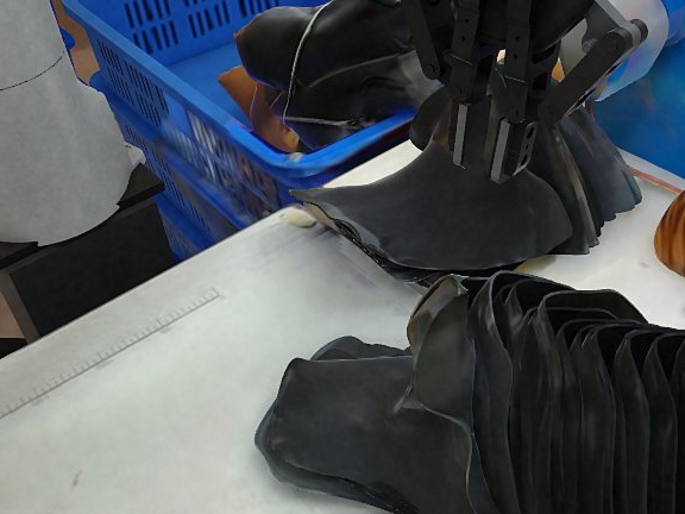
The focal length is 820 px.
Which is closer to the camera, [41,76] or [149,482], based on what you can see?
[149,482]

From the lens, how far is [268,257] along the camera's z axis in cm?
67.9

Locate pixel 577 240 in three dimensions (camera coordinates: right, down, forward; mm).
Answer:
(188, -13, 649)

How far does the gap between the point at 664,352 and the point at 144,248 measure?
520 mm

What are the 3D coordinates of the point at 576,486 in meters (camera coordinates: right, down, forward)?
(0.107, 0.105, 0.371)

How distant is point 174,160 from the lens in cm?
103.2

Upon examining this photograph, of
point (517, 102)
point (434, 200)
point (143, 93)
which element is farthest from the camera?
point (143, 93)

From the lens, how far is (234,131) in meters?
0.81

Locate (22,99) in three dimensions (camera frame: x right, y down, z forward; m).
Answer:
(-0.250, -0.123, 0.651)

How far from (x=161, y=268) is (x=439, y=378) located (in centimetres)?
44.5

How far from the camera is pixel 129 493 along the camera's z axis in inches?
20.48

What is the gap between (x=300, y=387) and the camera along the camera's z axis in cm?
53.3

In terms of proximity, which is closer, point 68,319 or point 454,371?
point 454,371

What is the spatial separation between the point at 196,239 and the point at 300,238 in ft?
1.53

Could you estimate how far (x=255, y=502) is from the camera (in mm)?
505

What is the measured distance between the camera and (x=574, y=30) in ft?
2.00

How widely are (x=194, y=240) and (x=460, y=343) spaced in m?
0.76

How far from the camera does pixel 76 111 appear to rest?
0.70m

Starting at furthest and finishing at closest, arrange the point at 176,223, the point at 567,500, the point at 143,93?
the point at 176,223 → the point at 143,93 → the point at 567,500

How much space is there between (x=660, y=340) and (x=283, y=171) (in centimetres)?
45.9

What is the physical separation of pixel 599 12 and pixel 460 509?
0.857ft

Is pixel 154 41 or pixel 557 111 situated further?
pixel 154 41

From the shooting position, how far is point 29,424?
22.49 inches
